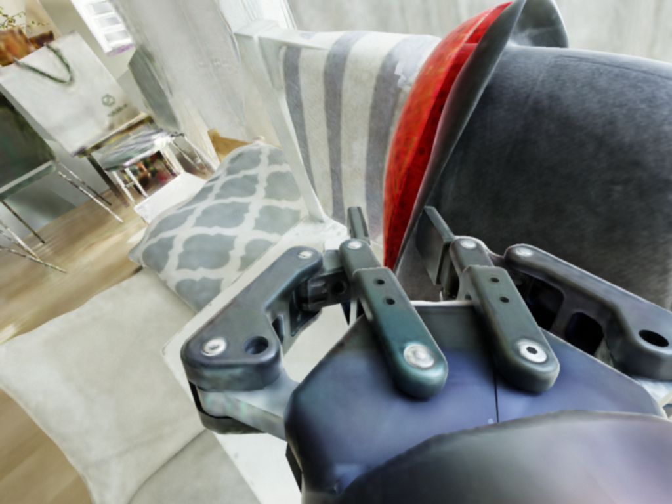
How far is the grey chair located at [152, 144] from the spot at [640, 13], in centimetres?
Roughly 192.8 cm
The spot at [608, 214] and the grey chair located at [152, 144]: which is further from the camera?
The grey chair located at [152, 144]
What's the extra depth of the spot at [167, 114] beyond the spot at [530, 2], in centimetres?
Roughly 162.0 cm
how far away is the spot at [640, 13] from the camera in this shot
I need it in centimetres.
Roughly 43.9 cm
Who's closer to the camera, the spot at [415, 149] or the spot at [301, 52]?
The spot at [415, 149]
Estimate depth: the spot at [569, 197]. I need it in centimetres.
Roughly 14.2 cm
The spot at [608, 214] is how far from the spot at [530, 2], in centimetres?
Roughly 11.3 cm
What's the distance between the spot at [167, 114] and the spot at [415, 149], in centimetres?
Roughly 199.5 cm
